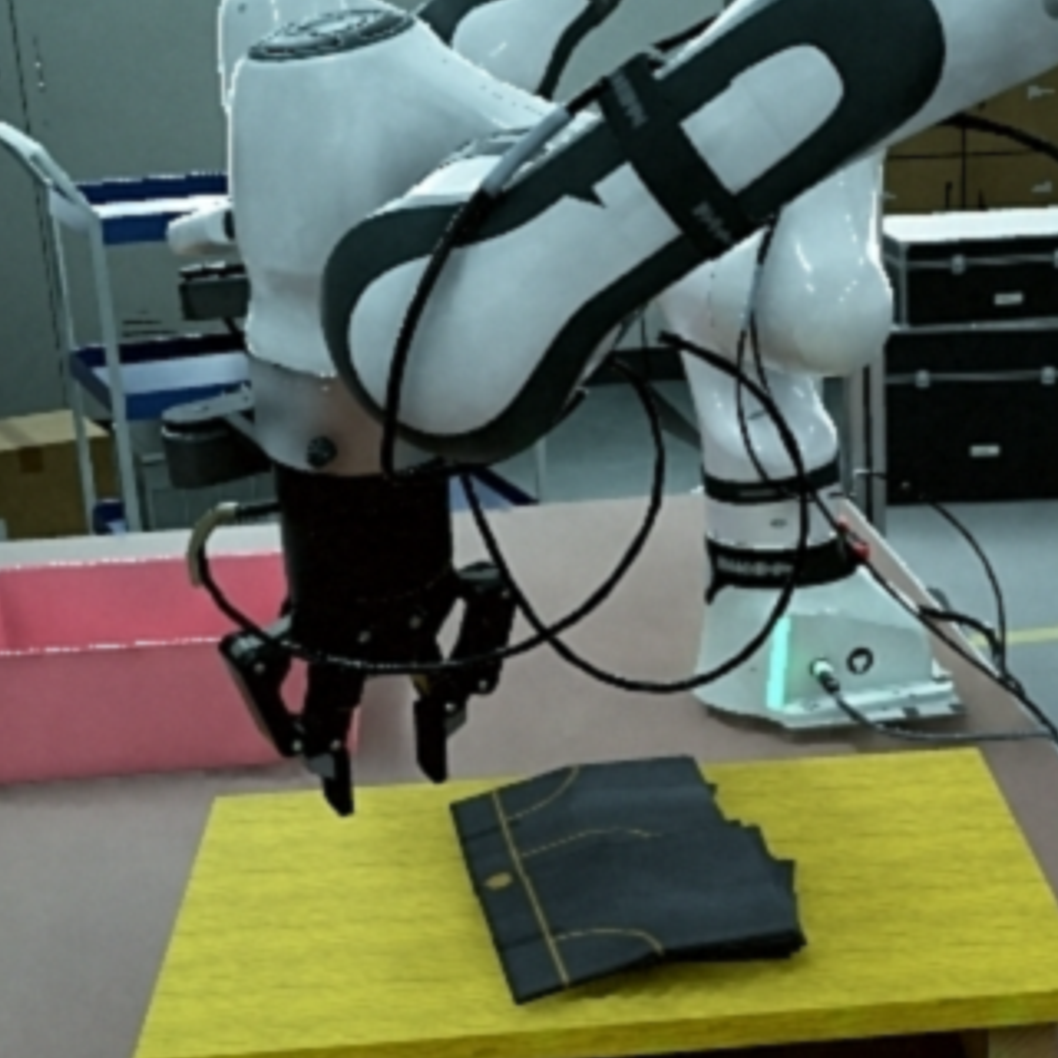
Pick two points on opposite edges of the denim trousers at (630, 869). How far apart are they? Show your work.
Actual span ≈ 17.5 cm
Edges: (479, 896), (766, 846)
Apparent span = sqrt((766 - 479)^2 + (896 - 846)^2) = 291 px
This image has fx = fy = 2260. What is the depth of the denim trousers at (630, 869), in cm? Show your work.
Distance = focal length * actual span / apparent span = 2260 * 17.5 / 291 = 135.9 cm
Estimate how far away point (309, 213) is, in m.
0.88
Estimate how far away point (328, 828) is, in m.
1.47
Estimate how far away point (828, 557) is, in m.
1.84
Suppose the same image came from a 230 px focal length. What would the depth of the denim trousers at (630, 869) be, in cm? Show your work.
Distance = focal length * actual span / apparent span = 230 * 17.5 / 291 = 13.8 cm
